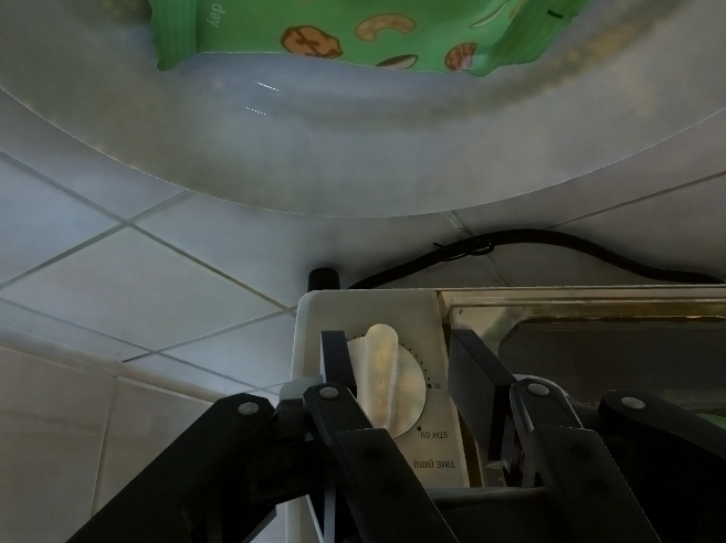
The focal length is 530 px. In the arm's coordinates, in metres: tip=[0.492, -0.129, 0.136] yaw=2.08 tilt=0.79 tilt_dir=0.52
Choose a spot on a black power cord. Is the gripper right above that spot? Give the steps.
Black power cord: at (479, 241)
Spot straight below the gripper: (378, 187)
Error right in the picture ~ 0.048 m
Error up in the picture ~ -0.031 m
Picture right, in the arm's axes = (cos(yaw), sin(yaw)) = (cos(2.08), sin(2.08)) = (-0.487, 0.873)
Picture up, in the arm's axes = (-sin(yaw), cos(yaw)) = (-0.873, -0.487)
Move = error right * picture right + error up * picture up = 0.048 * (-0.487, 0.873) + (-0.031) * (-0.873, -0.487) = (0.004, 0.057) m
Goal = tip + move = (0.492, -0.129) + (0.004, 0.057) = (0.496, -0.072) m
Length of the move = sqrt(0.004**2 + 0.057**2) = 0.057 m
Lined up (within 0.02 m)? 0.057 >= 0.02, so no
